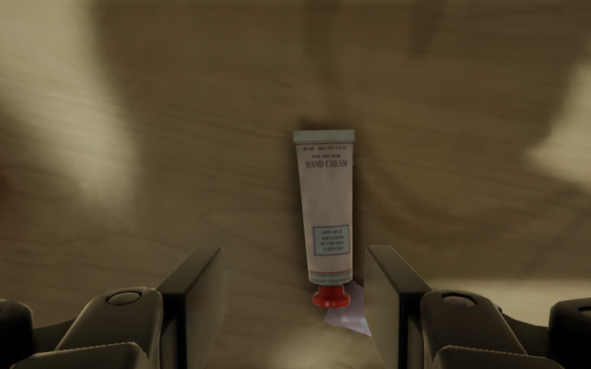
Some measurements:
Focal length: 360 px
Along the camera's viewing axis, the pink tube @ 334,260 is 16 cm out.
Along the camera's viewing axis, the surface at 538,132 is 17 cm out.
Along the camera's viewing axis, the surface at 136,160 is 17 cm out.
